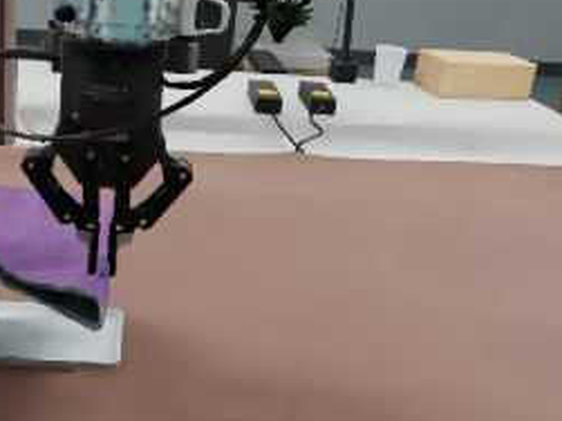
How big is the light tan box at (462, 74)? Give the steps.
Real size ≈ 26.5 cm
Edge pixels: (414, 72), (532, 78)
Size in the image = √((532 − 414)² + (78 − 72)²) = 118 px
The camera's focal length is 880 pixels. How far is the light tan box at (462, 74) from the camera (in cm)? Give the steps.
Depth = focal length × real size / size in the image = 880 × 26.5 / 118 = 197.6 cm
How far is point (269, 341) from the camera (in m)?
0.88
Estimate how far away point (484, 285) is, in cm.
106.1
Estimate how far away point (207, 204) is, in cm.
121.5
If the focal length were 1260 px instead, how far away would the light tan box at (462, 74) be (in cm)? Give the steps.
Depth = focal length × real size / size in the image = 1260 × 26.5 / 118 = 283.0 cm
